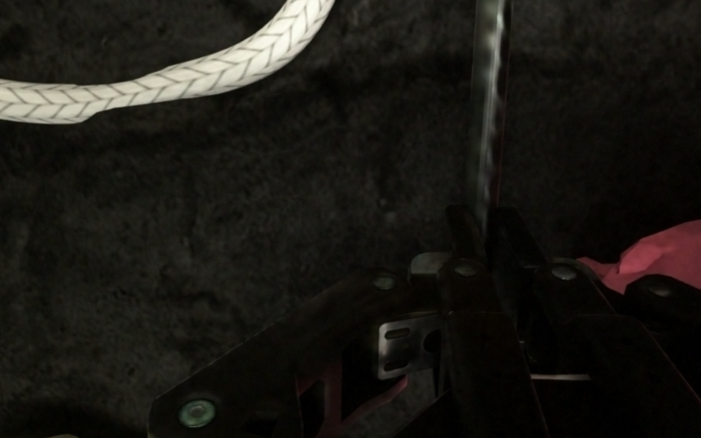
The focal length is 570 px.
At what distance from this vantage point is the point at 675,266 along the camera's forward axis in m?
0.170

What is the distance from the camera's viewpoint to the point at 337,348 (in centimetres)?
10.4

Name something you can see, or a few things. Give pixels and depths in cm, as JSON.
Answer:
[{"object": "white rope", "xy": [65, 102], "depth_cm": 19.1}]

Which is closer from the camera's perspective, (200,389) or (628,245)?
(200,389)

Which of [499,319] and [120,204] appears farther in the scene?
[120,204]

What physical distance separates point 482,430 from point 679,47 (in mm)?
170

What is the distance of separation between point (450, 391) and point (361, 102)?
0.407 ft

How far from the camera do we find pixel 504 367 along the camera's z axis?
0.087 meters

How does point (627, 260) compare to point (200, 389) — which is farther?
point (627, 260)

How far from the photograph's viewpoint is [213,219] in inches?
8.30

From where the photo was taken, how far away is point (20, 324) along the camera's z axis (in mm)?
223

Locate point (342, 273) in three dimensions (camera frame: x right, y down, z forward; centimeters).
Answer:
(-0.3, 2.1, 21.5)

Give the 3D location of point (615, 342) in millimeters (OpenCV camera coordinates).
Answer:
(44, 21, 93)

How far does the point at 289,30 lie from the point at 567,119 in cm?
10.1

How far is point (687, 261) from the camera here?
167 mm

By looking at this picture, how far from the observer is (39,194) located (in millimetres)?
212

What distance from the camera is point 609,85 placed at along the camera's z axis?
0.193 m

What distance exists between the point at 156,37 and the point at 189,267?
0.083 m
